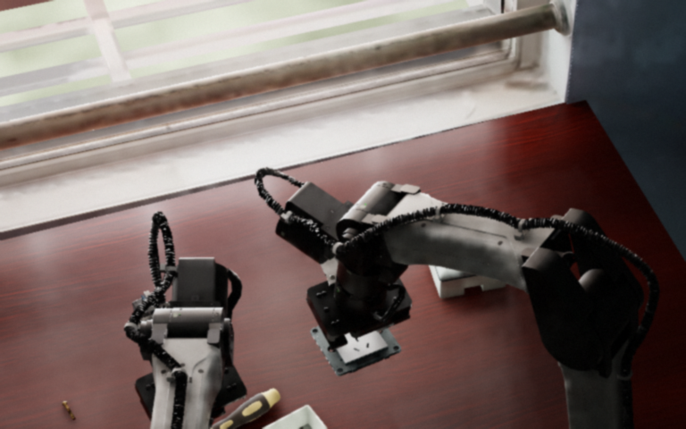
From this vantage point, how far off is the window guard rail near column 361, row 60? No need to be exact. 2.2 m
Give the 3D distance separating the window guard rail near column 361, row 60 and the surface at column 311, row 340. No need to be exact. 0.4 m
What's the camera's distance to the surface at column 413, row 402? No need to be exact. 2.0 m
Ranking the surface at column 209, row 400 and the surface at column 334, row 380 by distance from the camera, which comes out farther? the surface at column 334, row 380
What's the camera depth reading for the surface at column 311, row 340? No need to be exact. 2.1 m
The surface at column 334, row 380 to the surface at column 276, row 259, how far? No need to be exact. 0.2 m
